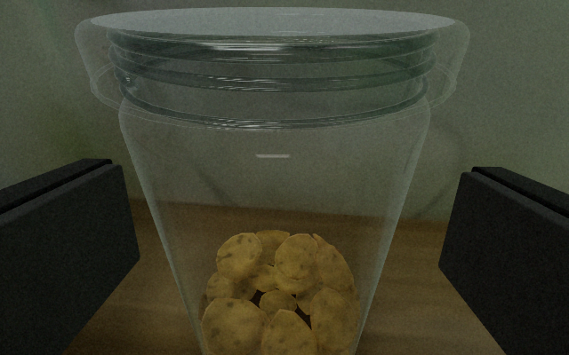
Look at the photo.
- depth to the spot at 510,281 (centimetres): 4.8
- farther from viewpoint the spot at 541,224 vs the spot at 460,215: spot at 460,215
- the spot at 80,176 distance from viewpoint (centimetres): 5.5
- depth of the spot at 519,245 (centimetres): 4.6
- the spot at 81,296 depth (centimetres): 5.2
